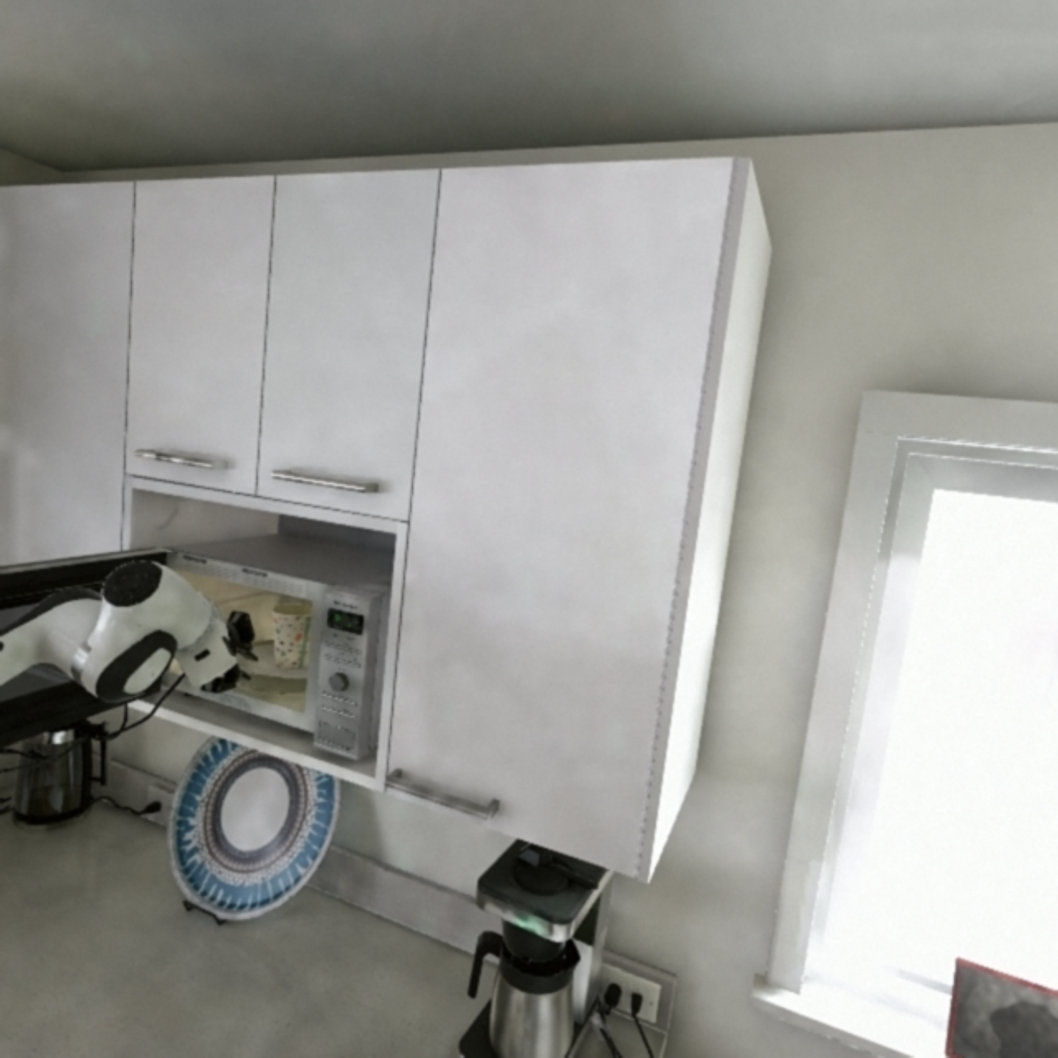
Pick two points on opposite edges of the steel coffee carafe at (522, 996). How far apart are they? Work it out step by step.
True size ≈ 18.6 cm
Opposite edges: (468, 991), (573, 1001)
Apparent size = √((573 - 468)² + (1001 - 991)²) = 105 px
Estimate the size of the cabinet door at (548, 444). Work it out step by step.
True size ≈ 91.2 cm
Opposite edges: (495, 831), (588, 162)
Apparent size = √((588 - 495)² + (831 - 162)²) = 675 px
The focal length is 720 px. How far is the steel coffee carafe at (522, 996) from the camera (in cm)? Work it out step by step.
Depth = focal length × true size / apparent size = 720 × 18.6 / 105 = 127.5 cm
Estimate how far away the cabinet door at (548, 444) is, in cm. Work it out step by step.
Depth = focal length × true size / apparent size = 720 × 91.2 / 675 = 97.3 cm
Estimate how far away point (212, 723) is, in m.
1.234
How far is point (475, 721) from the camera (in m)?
1.030
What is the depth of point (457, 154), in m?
1.386
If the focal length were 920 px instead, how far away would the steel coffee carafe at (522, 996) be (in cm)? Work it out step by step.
Depth = focal length × true size / apparent size = 920 × 18.6 / 105 = 163.0 cm
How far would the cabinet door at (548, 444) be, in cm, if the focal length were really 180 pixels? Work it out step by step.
Depth = focal length × true size / apparent size = 180 × 91.2 / 675 = 24.3 cm
